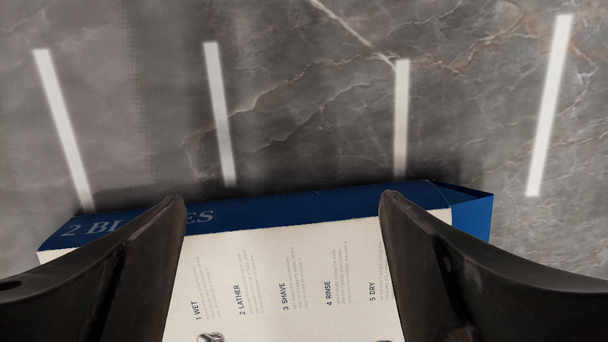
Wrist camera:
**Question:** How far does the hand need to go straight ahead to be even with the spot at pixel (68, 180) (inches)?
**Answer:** 1.5 inches.

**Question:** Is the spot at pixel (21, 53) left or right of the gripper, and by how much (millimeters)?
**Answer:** 115 millimeters left.

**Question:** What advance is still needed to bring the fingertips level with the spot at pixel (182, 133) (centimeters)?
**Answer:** 5.0 centimeters.

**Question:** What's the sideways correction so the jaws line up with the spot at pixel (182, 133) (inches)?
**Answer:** 2.0 inches left.

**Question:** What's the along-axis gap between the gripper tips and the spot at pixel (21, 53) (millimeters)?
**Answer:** 69 millimeters.

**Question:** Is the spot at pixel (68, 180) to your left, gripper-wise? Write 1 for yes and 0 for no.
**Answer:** 1

